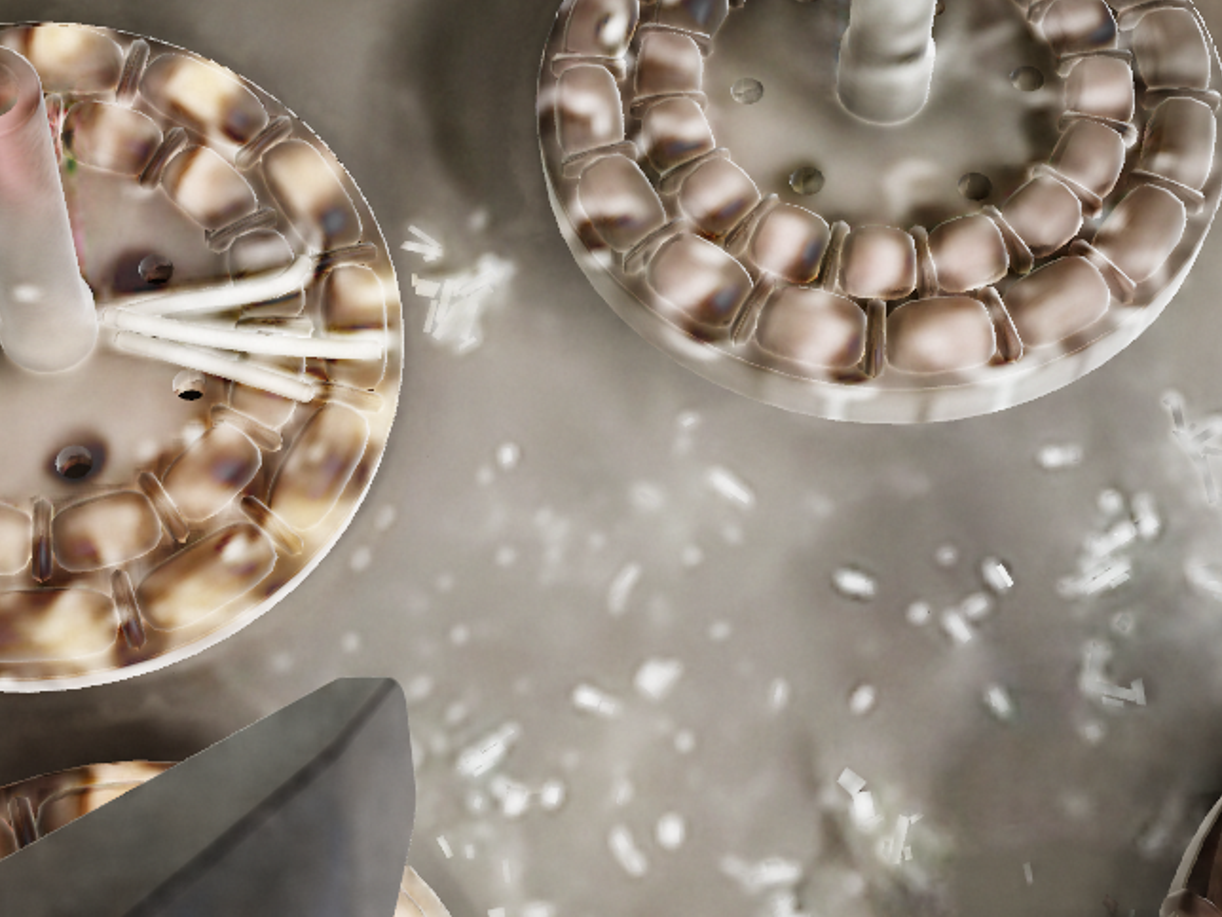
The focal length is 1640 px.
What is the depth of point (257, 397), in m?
0.325
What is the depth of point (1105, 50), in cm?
32.9
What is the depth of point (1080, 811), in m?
0.331
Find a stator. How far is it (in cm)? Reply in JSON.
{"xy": [786, 179], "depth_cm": 31.8}
